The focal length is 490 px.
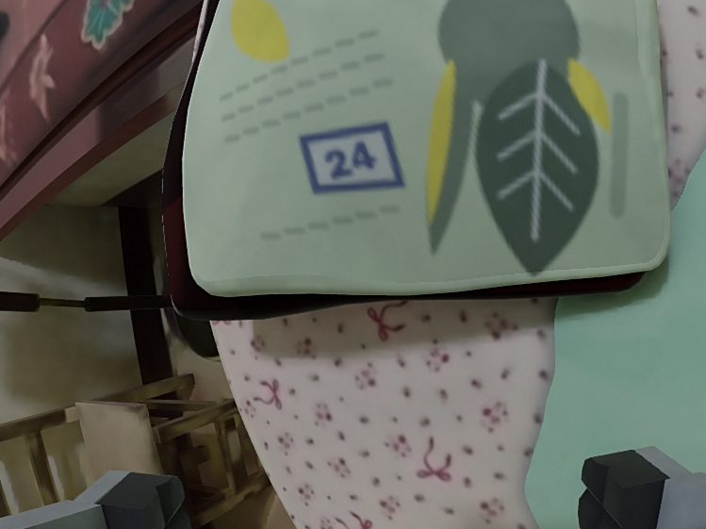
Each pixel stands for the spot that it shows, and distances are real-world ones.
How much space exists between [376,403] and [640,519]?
0.241 metres

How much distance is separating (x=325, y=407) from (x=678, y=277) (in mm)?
231

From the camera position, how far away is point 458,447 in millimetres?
270

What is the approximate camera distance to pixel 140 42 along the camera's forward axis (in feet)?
1.841

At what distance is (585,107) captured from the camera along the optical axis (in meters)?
0.160

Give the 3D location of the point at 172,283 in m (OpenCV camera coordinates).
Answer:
(-0.106, 0.010, 0.277)

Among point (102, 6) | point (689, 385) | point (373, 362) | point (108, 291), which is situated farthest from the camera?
point (108, 291)

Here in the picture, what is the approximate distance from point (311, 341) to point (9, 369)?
1.242 meters

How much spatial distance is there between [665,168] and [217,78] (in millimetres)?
196

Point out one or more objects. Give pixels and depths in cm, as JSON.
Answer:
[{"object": "wooden chair", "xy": [123, 421], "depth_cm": 104.8}]

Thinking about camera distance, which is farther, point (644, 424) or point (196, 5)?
point (196, 5)

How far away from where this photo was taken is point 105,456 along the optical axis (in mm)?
1124

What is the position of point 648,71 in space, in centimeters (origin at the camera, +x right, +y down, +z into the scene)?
(11.3, -7.7, 15.7)

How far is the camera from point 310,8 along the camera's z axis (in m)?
0.180

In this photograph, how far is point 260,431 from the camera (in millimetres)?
357

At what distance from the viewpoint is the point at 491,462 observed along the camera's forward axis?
10.20 inches

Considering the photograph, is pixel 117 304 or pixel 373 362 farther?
pixel 117 304

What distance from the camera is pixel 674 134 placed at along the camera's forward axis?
20.1 cm
